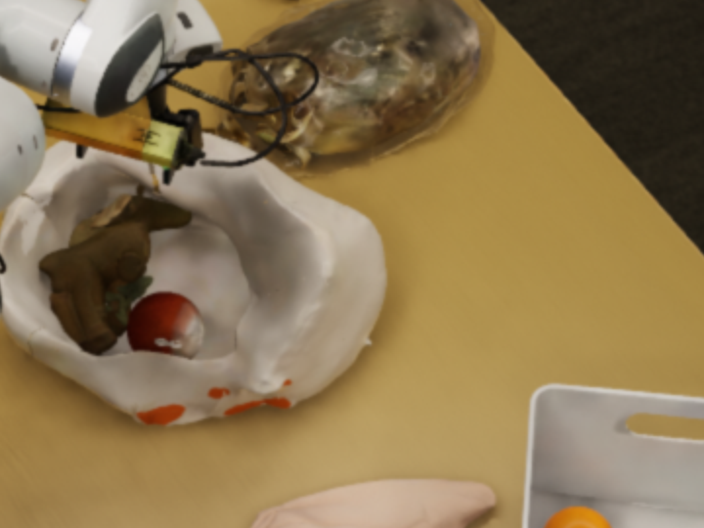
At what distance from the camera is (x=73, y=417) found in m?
4.322

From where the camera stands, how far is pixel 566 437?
4239mm

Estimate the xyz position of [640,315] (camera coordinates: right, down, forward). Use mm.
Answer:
(297, 53, 4442)

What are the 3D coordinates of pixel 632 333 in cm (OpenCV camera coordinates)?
(28.8, 7.1, 442.8)

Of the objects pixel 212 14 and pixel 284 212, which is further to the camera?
pixel 212 14

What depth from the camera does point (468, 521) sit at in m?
4.268

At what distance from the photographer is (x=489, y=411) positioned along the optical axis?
4.360 metres

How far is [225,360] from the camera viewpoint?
14.130ft

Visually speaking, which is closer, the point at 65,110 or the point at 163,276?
the point at 65,110

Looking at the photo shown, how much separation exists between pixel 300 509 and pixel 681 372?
0.435 m

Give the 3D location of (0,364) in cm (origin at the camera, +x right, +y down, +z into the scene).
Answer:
(-35.6, 10.2, 435.3)

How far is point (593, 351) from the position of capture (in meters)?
4.412

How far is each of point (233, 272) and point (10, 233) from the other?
9.68 inches

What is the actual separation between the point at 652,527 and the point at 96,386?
0.571m

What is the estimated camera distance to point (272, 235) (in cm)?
432.3

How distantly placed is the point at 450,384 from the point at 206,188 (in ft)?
1.043

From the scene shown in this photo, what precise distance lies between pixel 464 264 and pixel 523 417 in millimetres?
195

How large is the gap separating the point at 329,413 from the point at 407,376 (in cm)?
9.3

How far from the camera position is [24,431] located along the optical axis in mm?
4308

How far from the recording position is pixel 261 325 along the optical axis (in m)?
4.305
